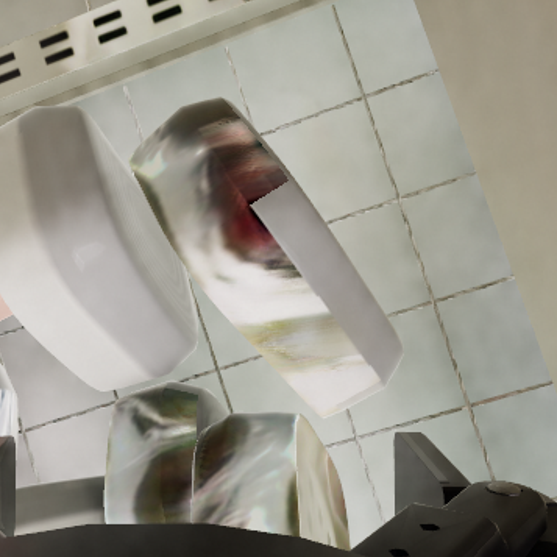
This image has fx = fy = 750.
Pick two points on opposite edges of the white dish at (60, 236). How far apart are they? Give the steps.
Real span: about 12.4 cm
Opposite edges: (5, 123), (148, 380)
Apparent span = sqrt((148 - 5)^2 + (380 - 123)^2) = 294 px
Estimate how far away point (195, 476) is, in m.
0.303
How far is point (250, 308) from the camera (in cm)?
25.5
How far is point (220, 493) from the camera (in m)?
0.292
